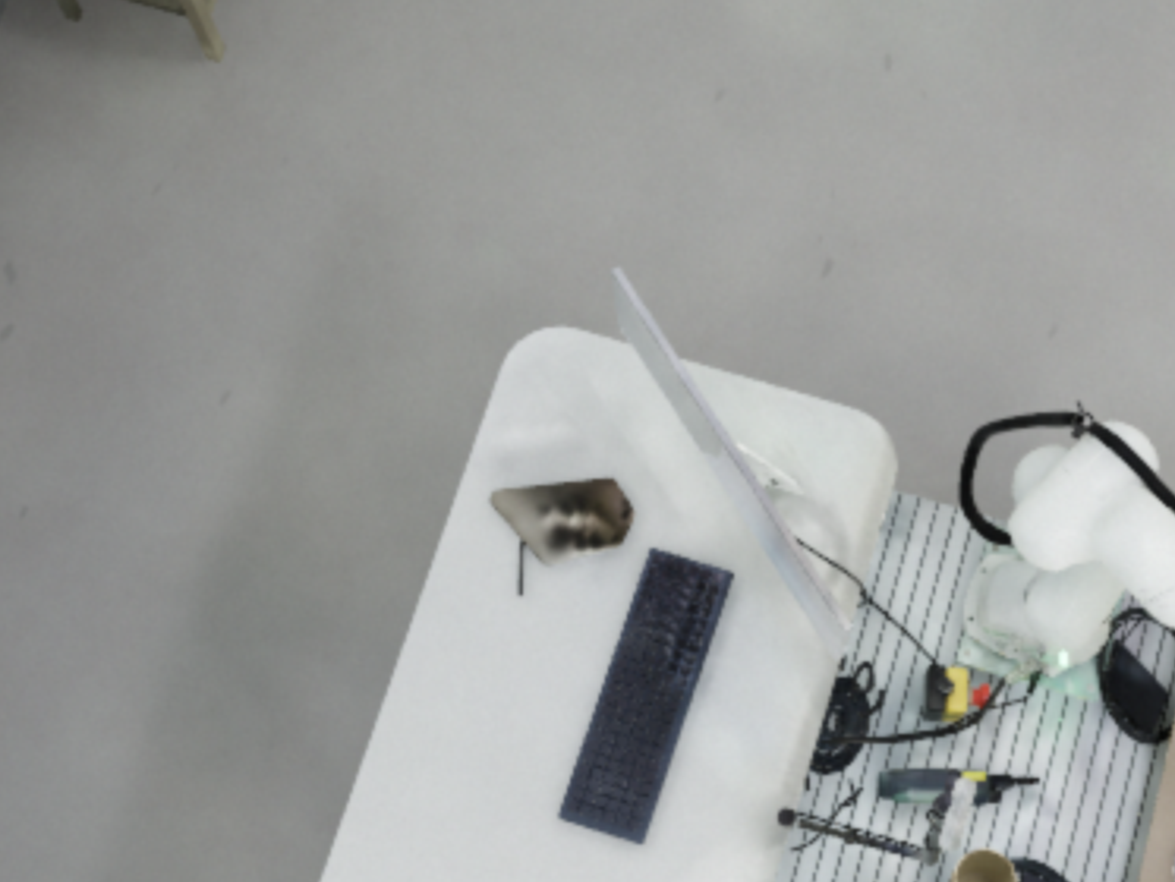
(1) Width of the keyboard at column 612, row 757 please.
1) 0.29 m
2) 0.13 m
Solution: 2
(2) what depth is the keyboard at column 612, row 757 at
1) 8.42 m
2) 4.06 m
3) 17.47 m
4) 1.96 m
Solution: 2
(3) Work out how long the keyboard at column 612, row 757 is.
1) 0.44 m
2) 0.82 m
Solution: 1
